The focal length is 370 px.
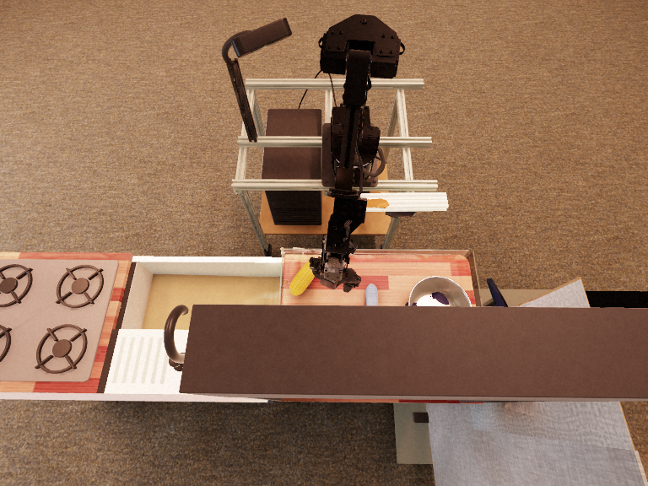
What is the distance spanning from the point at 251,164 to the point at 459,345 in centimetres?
138.7

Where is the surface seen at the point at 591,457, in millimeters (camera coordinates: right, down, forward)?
(350, 280, 477)

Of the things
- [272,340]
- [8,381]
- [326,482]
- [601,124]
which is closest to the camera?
[272,340]

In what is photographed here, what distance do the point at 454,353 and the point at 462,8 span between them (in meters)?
2.19

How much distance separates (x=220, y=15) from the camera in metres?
1.89

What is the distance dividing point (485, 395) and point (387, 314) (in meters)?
0.08

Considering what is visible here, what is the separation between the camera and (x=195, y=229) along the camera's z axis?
139.1 cm

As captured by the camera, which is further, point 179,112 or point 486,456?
point 179,112

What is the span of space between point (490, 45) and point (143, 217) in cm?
178.4

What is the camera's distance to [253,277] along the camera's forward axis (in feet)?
2.85

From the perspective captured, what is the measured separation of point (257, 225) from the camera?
3.590 ft

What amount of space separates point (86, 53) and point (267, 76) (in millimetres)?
912

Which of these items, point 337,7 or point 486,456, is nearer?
point 486,456

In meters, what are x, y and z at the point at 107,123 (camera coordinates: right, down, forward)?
(-0.951, -0.524, 1.606)

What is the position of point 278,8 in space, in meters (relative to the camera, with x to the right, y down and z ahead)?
(-0.241, -1.229, 1.913)

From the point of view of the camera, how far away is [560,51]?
176.3cm

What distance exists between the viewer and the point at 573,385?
0.753 ft

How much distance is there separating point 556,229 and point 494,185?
28.0 centimetres

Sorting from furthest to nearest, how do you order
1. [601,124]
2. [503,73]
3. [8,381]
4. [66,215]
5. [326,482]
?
[503,73] → [601,124] → [66,215] → [326,482] → [8,381]

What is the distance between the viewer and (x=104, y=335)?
2.343 feet

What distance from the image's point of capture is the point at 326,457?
1.08 m

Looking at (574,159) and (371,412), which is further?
(574,159)

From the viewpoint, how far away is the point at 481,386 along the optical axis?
23.0 centimetres
